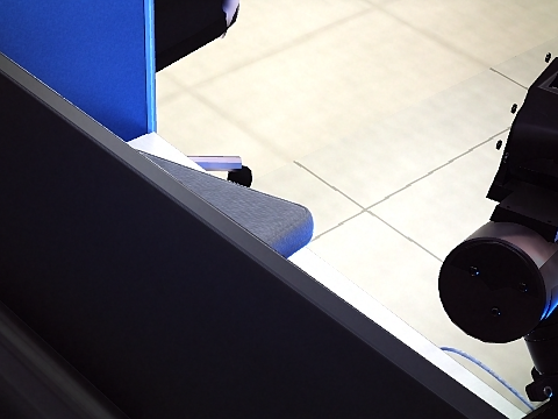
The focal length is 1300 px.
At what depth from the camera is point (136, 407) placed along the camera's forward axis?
0.51 metres

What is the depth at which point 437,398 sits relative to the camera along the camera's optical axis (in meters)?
0.36

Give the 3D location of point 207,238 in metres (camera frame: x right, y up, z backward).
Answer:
(-0.023, -0.009, -0.417)

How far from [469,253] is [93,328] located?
0.939 feet

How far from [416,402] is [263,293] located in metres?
0.06

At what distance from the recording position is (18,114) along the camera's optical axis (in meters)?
0.48

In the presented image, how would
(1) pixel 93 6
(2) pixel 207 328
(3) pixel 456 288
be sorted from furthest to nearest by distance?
(1) pixel 93 6 → (3) pixel 456 288 → (2) pixel 207 328

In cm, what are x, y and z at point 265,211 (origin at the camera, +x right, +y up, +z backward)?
(-1.2, -0.2, -115.7)

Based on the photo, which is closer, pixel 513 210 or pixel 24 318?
pixel 24 318

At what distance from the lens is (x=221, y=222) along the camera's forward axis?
1.362 ft

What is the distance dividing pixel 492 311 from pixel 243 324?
33.8 cm

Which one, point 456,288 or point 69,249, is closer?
point 69,249

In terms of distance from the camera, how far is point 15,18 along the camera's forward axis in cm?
118.0

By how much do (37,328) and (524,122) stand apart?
340 mm

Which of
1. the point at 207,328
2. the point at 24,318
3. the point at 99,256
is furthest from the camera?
the point at 24,318

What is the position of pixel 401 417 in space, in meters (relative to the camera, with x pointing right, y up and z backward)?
(0.035, -0.060, -0.376)

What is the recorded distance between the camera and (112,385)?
0.52 m

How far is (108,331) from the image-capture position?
0.50 metres

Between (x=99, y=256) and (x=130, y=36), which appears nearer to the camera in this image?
(x=99, y=256)

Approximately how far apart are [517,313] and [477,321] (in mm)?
25

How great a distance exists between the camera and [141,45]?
4.265 feet

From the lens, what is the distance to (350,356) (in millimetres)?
383

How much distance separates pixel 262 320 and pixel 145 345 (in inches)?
3.23
